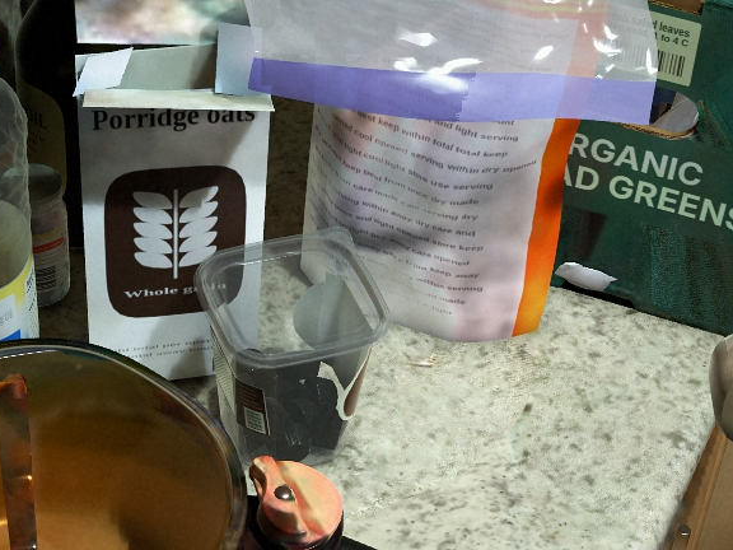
**What is the distance between the camera and the surface at x=101, y=298, in m?**
roughly 1.22 m

**So how far away from us is the surface at x=158, y=371 in this picture, in m?**
roughly 1.28 m

**the depth at the surface at x=146, y=273, in m?**
roughly 1.21 m

**What's the camera's distance to the surface at x=658, y=346, in m?**
roughly 1.35 m

**Any idea how far the surface at x=101, y=298 is from the surface at x=158, y=371, in m?**
roughly 0.08 m

**What distance separates the surface at x=202, y=24 from the camera, in m?**
roughly 1.17 m

**Work out how far the surface at x=94, y=69 is from the camera's viewpoint. (in m)**
roughly 1.13 m

**Looking at this photo, what's the depth of the surface at x=727, y=418, in m?**
roughly 0.60 m

